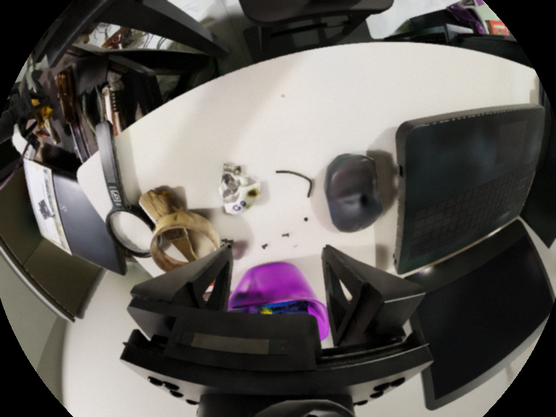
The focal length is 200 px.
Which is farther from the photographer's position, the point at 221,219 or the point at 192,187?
the point at 221,219

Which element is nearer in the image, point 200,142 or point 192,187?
point 200,142

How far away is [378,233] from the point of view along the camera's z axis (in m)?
0.28

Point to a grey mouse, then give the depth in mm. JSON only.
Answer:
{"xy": [356, 176], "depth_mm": 189}

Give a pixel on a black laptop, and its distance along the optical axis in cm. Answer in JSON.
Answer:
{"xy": [489, 187], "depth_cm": 18.3}

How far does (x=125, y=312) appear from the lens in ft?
2.11

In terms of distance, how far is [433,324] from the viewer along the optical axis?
222 mm

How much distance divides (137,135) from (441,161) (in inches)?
13.36

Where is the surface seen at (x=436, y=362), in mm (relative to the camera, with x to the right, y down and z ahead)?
(252, 245, 180)

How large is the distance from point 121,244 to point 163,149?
0.18m

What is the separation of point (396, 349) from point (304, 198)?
19.8 centimetres

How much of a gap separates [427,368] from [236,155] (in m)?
0.42

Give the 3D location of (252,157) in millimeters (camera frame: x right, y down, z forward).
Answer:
(-27, -53, 204)

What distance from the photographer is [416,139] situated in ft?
0.52

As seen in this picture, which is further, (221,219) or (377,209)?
(221,219)

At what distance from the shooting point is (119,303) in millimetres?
699

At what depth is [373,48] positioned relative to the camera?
13.8cm

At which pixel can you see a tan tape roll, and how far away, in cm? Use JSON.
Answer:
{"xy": [160, 260], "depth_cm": 22.9}

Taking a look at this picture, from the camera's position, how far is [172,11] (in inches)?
8.54

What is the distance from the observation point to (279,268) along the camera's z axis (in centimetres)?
27.1

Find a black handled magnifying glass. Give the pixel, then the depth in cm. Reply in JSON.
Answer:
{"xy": [131, 227], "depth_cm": 22.7}
